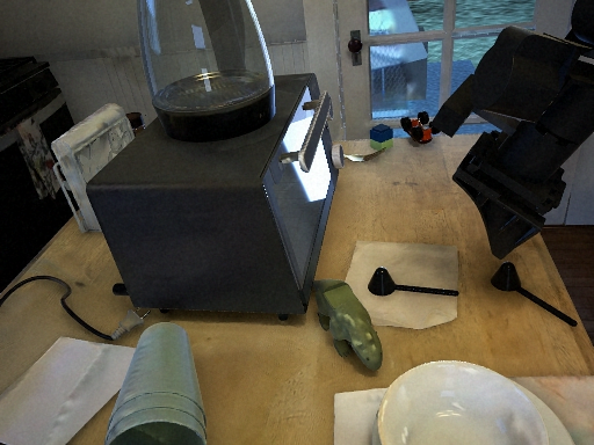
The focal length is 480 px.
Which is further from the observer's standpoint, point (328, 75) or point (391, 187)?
point (328, 75)

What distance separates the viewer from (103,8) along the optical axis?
1920mm

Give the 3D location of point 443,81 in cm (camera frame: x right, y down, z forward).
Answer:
(57.7, -55.4, 189.4)

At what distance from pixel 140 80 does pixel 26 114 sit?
46.8 cm

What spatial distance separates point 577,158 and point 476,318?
1.725 metres

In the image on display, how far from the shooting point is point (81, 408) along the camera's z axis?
52.6 cm

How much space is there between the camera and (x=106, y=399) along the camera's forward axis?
53.4 centimetres

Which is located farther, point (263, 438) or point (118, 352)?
point (118, 352)

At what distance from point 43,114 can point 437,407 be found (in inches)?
75.32

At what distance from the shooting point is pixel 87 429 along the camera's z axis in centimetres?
51.0

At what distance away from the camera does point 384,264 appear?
2.198 feet

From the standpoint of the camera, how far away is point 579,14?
0.416m

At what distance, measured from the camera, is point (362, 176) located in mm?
887

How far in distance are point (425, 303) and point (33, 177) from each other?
1711 mm

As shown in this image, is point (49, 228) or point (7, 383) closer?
point (7, 383)

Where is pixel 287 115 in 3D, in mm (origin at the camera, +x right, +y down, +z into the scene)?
(-13, -139, 625)

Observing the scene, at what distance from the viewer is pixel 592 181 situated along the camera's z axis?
203.7 cm
